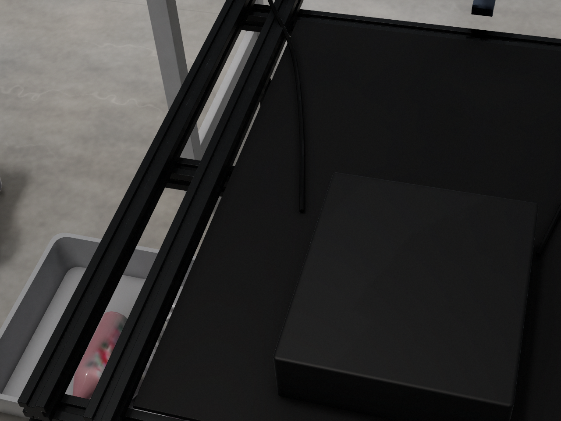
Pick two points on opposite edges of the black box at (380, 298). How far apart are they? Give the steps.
Real span ≈ 23.0 cm
Edges: (296, 285), (524, 320)
Span in pixels = √((524 − 296)² + (320 − 285)²) = 231 px
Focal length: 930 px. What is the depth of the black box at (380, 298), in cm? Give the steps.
Depth = focal length × real span ÷ span in pixels = 930 × 23.0 ÷ 231 = 92.6 cm
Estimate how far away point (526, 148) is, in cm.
116.8
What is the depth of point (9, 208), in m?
2.151
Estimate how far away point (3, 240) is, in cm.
208.4
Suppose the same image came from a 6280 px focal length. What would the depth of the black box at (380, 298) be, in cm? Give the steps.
Depth = focal length × real span ÷ span in pixels = 6280 × 23.0 ÷ 231 = 625.3 cm
